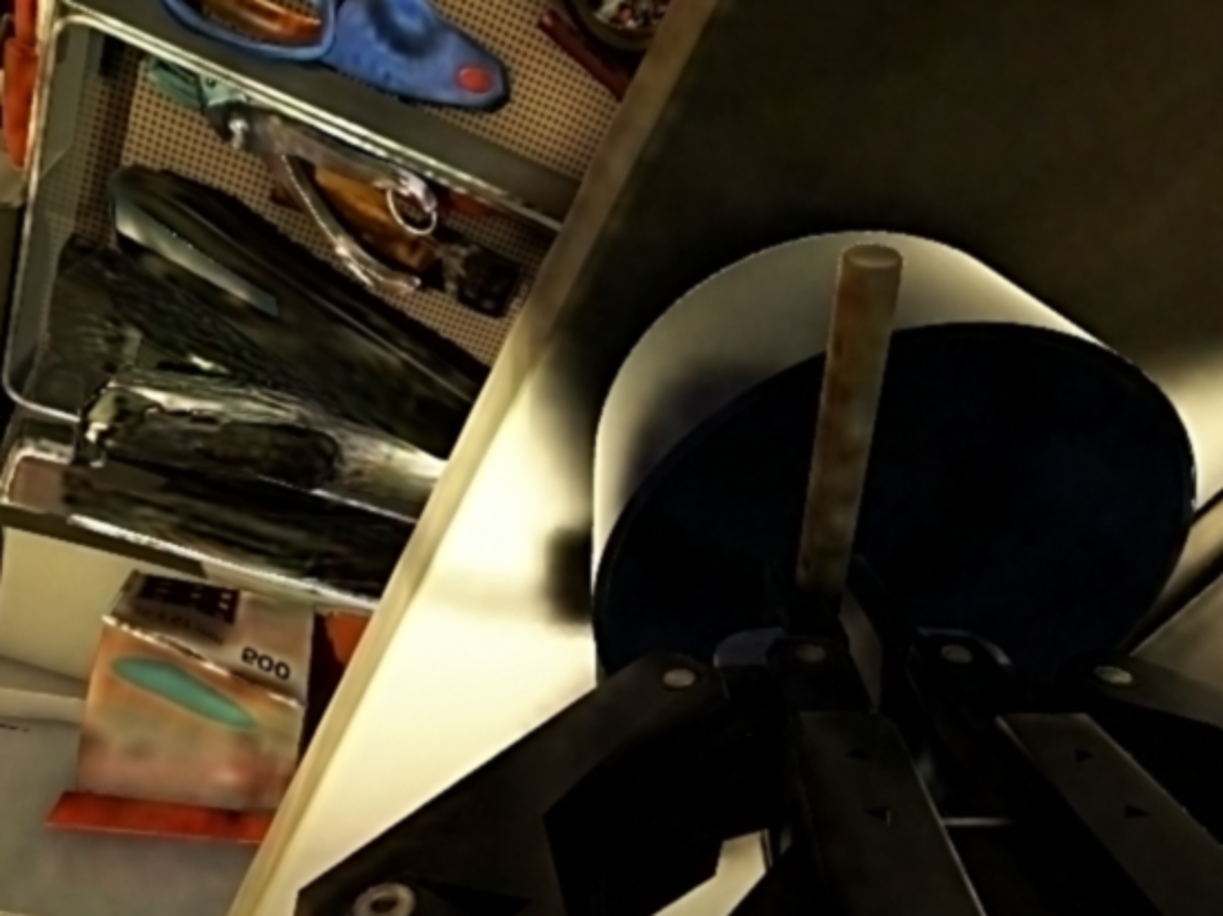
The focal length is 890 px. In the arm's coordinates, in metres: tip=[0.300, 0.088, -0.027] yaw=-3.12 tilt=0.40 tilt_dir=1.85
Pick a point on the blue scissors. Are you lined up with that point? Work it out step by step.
Blue scissors: at (363, 30)
Spot straight below the gripper: (757, 472)
Error right in the image ≈ -0.098 m
Error up in the image ≈ 0.059 m
Image right, in the arm's axes = (cos(yaw), sin(yaw)) = (cos(-3.12), sin(-3.12)) = (-1.000, -0.022)
Image up, in the arm's axes = (-sin(yaw), cos(yaw)) = (0.022, -1.000)
Move = error right * image right + error up * image up = -0.098 * (-1.000, -0.022) + 0.059 * (0.022, -1.000) = (0.099, -0.057) m
Goal = tip + move = (0.300, 0.088) + (0.099, -0.057) = (0.399, 0.031) m
Length of the move = sqrt(0.099^2 + (-0.057)^2) = 0.114 m
Lined up (within 0.02 m)? 0.114 >= 0.02, so no
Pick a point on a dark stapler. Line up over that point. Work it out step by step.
Dark stapler: at (370, 367)
Spot straight below the gripper: (757, 472)
Error right in the image ≈ -0.111 m
Error up in the image ≈ -0.061 m (measured in the arm's xy plane; from this camera angle, the point appears above the landing spot)
Image right, in the arm's axes = (cos(yaw), sin(yaw)) = (cos(-3.12), sin(-3.12)) = (-1.000, -0.022)
Image up, in the arm's axes = (-sin(yaw), cos(yaw)) = (0.022, -1.000)
Move = error right * image right + error up * image up = -0.111 * (-1.000, -0.022) + (-0.061) * (0.022, -1.000) = (0.110, 0.063) m
Goal = tip + move = (0.300, 0.088) + (0.110, 0.063) = (0.410, 0.151) m
Length of the move = sqrt(0.110^2 + 0.063^2) = 0.127 m
Lined up already (within 0.02 m)? 0.127 >= 0.02, so no
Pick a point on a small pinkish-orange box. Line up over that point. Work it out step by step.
Small pinkish-orange box: at (179, 679)
Spot straight below the gripper: (757, 472)
Error right in the image ≈ -0.212 m
Error up in the image ≈ -0.197 m
Image right, in the arm's axes = (cos(yaw), sin(yaw)) = (cos(-3.12), sin(-3.12)) = (-1.000, -0.022)
Image up, in the arm's axes = (-sin(yaw), cos(yaw)) = (0.022, -1.000)
Move = error right * image right + error up * image up = -0.212 * (-1.000, -0.022) + (-0.197) * (0.022, -1.000) = (0.208, 0.202) m
Goal = tip + move = (0.300, 0.088) + (0.208, 0.202) = (0.508, 0.290) m
Length of the move = sqrt(0.208^2 + 0.202^2) = 0.290 m
Lined up already (within 0.02 m)? 0.290 >= 0.02, so no
